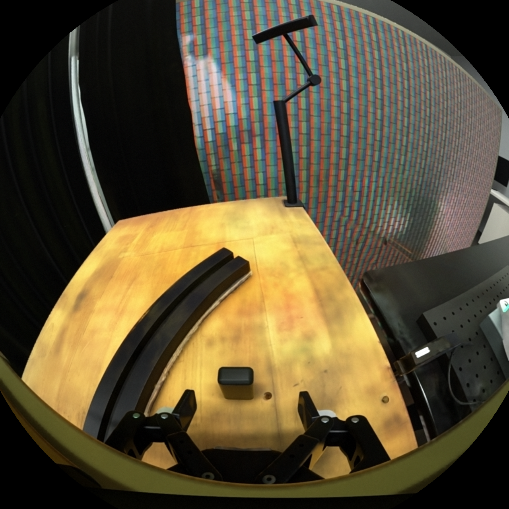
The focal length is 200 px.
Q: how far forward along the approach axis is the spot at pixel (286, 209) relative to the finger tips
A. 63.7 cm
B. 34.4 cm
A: B. 34.4 cm
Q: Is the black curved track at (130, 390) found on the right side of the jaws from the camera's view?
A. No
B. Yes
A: A. No
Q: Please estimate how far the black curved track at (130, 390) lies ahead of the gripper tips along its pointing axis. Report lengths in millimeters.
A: 5 mm
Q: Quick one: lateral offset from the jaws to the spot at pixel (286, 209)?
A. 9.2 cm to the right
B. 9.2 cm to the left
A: A. 9.2 cm to the right
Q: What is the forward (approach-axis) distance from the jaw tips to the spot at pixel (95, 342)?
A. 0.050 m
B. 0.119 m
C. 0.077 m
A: C. 0.077 m
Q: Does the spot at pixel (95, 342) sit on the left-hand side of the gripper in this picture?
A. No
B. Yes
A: B. Yes
